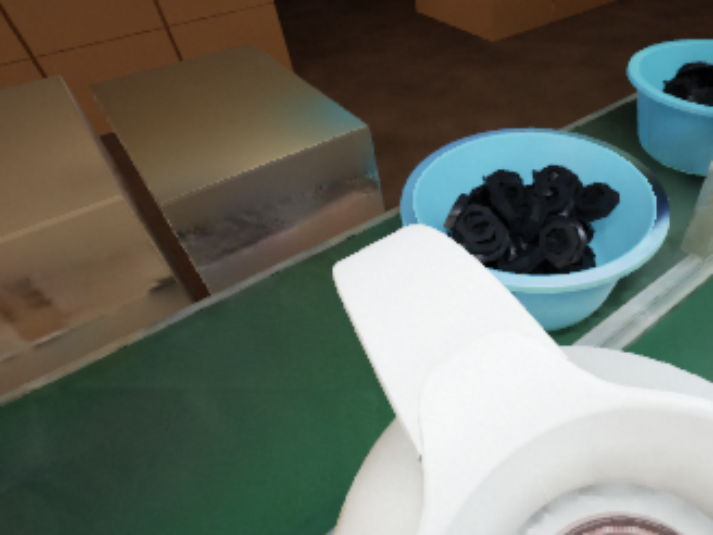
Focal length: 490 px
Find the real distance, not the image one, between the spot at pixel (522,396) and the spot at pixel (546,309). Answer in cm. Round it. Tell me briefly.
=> I'd say 44 centimeters.
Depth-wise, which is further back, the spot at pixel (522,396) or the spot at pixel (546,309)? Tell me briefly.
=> the spot at pixel (546,309)
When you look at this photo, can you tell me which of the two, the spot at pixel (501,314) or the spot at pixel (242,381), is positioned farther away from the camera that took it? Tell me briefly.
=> The spot at pixel (242,381) is farther.
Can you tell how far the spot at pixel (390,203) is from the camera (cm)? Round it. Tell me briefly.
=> Estimated at 202 centimeters.
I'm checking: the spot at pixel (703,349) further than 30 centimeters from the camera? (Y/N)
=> Y.
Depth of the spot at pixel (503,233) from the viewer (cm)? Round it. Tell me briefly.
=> Roughly 51 centimeters from the viewpoint.
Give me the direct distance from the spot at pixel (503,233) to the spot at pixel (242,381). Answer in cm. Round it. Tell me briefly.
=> I'd say 34 centimeters.
